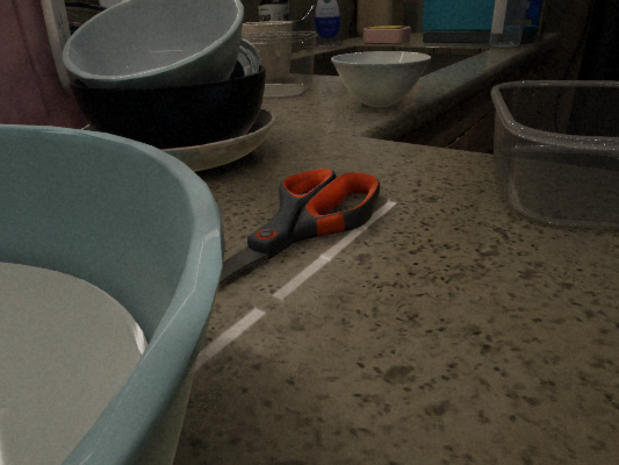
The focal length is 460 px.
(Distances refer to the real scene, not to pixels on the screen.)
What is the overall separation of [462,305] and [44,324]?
17.4 cm

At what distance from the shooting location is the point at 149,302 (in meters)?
0.129

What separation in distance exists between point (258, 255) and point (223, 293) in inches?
1.35

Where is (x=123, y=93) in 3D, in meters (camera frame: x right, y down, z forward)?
(-0.138, -0.103, 0.338)

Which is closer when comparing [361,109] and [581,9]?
[361,109]

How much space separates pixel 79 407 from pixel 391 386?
0.351 ft

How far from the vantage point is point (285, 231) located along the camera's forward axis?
269mm

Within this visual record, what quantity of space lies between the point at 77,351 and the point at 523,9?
1257mm

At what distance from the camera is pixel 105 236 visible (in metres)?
0.149

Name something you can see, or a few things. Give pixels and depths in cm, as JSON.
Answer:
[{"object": "white bowl", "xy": [367, 83], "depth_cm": 55.9}, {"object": "scissors", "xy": [307, 219], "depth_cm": 28.0}]

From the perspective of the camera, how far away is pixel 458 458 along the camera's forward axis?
14.6 centimetres

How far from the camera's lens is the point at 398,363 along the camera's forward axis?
18.5 cm

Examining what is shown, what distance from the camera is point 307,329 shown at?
20.6 cm

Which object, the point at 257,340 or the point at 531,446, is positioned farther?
the point at 257,340

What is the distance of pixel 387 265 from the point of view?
0.825 feet

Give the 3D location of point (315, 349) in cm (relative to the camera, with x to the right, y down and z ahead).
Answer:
(0.2, 5.0, 19.4)

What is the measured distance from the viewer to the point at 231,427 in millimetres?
160
